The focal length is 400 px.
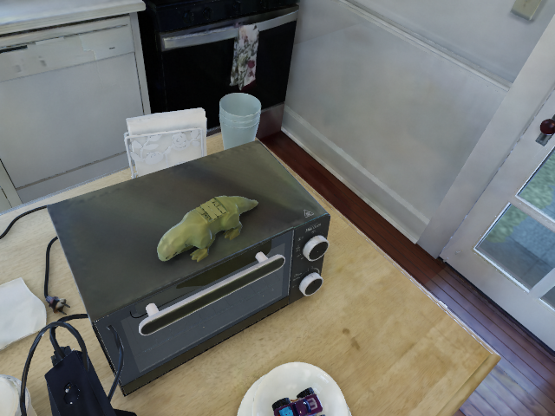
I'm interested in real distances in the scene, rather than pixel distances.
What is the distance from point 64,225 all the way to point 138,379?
237 mm

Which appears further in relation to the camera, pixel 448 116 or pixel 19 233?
pixel 448 116

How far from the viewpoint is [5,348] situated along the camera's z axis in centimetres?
62.1

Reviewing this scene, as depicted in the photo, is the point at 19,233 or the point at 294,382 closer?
the point at 294,382

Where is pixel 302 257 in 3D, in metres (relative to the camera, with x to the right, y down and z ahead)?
(0.039, 0.079, 0.639)

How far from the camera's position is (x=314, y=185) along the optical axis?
2287 mm

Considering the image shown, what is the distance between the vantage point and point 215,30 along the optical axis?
176.8 cm

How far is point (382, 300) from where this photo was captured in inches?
29.91

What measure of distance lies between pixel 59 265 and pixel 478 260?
1733mm

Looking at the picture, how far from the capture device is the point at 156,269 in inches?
20.10

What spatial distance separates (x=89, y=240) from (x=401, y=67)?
1611 mm

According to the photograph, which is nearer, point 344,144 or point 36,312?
point 36,312

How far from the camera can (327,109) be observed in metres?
2.24

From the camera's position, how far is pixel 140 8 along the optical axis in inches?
60.39

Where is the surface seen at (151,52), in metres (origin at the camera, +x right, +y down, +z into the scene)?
(-0.548, -0.676, 1.740)

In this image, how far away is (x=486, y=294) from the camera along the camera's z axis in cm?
188.4

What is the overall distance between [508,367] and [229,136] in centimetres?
157.1
